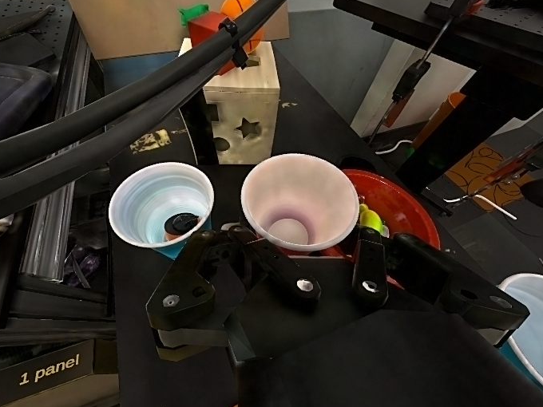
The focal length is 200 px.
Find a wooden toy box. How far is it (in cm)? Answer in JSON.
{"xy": [256, 125], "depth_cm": 31.0}
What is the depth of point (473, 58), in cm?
26.5
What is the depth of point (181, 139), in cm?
40.3
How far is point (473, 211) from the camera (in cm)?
126.4
